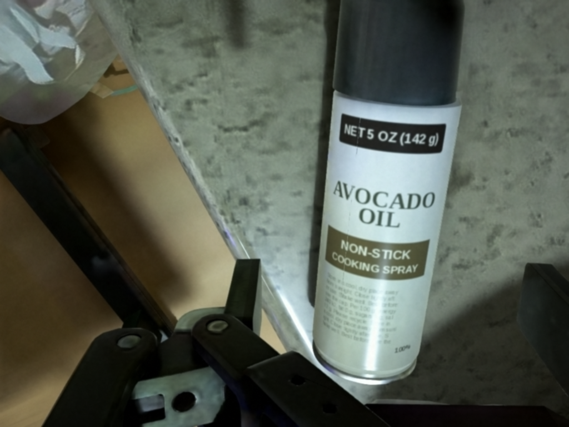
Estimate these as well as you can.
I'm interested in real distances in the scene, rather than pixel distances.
Point <6, 132> and point <377, 319>: distance?
=> Around 1012 millimetres.
Point <490, 82> and point <401, 28>: distance?
=> Around 82 millimetres.
Point <126, 287> and point <39, 290>: distance?
=> Around 222 millimetres.
Point <509, 264> is how far from the camera?
=> Depth: 277 millimetres.
